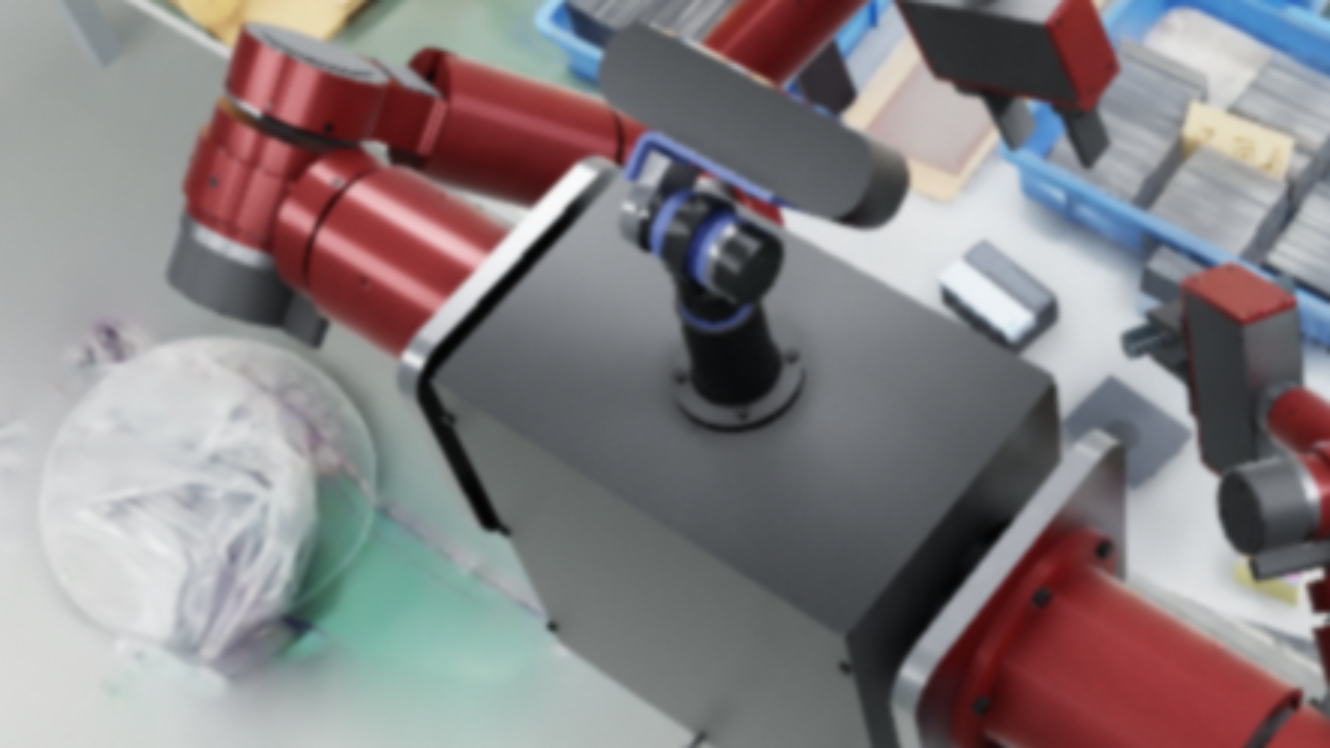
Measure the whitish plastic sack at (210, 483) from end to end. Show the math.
Physical span ≈ 40.9 cm
Endpoints: (84, 611), (322, 372)
Span in pixels = √((322 - 84)² + (611 - 372)²) = 337 px
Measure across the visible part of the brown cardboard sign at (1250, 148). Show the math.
Physical span ≈ 9.2 cm
Endpoints: (1183, 129), (1288, 159)
Span in pixels = √((1288 - 1183)² + (159 - 129)²) = 109 px
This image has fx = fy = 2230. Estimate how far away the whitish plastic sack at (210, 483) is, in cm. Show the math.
Distance = focal length × physical span / span in pixels = 2230 × 40.9 / 337 = 270.6 cm
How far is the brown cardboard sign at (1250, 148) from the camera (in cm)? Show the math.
Distance = focal length × physical span / span in pixels = 2230 × 9.2 / 109 = 188.2 cm
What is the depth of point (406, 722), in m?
2.61
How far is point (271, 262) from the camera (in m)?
1.40
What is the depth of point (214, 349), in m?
2.77
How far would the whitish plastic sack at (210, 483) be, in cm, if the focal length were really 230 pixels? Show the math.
Distance = focal length × physical span / span in pixels = 230 × 40.9 / 337 = 27.9 cm
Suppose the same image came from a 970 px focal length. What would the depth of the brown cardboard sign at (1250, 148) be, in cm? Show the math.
Distance = focal length × physical span / span in pixels = 970 × 9.2 / 109 = 81.9 cm
